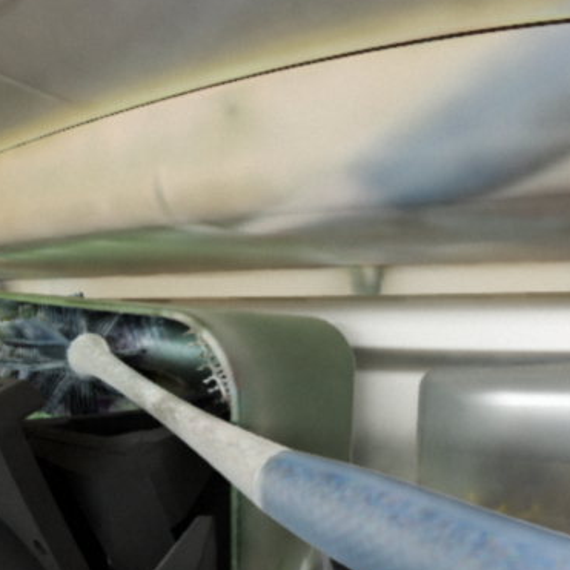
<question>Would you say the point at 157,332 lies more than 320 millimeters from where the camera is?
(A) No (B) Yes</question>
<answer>A</answer>
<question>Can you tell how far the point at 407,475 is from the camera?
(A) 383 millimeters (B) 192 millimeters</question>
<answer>B</answer>
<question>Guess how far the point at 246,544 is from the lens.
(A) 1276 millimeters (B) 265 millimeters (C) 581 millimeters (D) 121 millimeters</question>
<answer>D</answer>
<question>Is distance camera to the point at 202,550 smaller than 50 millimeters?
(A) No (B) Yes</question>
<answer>A</answer>
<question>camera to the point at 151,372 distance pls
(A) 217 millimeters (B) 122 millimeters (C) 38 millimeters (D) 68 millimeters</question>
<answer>A</answer>
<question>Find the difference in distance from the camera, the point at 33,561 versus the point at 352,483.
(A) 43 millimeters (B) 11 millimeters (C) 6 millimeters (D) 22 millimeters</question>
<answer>D</answer>
